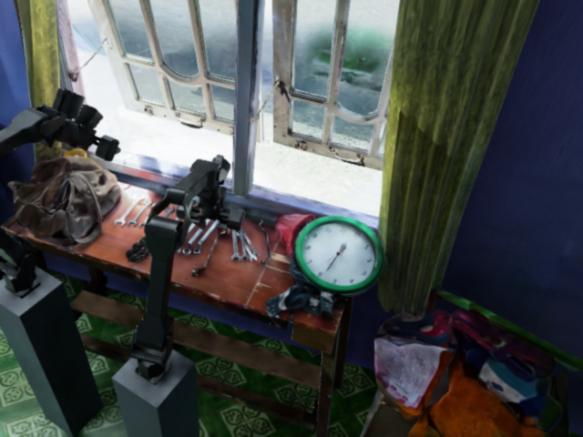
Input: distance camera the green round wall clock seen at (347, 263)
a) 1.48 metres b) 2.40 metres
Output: a)
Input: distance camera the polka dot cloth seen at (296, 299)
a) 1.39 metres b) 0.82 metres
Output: a)
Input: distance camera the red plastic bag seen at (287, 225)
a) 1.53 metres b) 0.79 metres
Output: a)
